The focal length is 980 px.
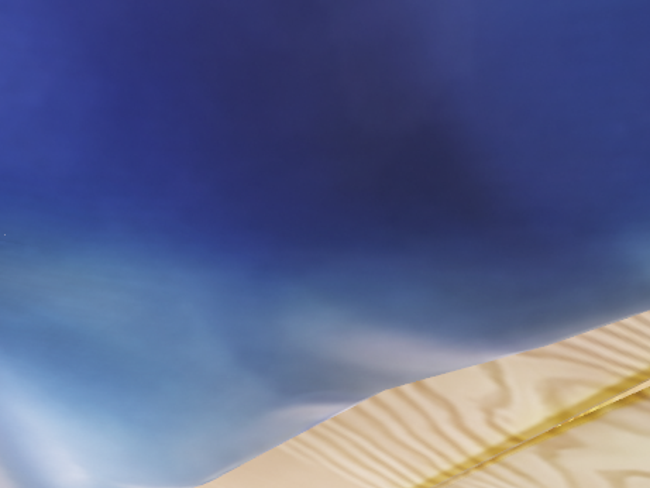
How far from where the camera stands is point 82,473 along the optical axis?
252 millimetres

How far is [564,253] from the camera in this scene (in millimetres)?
151

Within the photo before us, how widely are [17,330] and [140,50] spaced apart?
8.2 centimetres

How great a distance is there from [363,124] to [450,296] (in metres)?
0.041

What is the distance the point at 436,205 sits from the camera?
143mm

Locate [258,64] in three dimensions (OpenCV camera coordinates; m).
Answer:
(-0.009, -0.023, 0.127)

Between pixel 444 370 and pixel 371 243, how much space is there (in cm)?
5.6

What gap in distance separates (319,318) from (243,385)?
35 mm

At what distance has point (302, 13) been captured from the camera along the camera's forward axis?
121 millimetres

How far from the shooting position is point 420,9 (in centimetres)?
12.0

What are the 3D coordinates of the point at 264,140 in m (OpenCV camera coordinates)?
(-0.009, -0.014, 0.137)

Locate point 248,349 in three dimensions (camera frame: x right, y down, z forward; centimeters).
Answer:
(-1.4, 2.0, 18.2)

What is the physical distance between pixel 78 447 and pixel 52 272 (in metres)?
0.081

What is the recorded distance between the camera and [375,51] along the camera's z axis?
0.409 ft

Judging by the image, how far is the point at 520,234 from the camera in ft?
0.484

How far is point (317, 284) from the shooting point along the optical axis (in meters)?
0.161

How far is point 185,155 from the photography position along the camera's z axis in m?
0.140

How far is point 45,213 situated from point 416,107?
0.202 feet
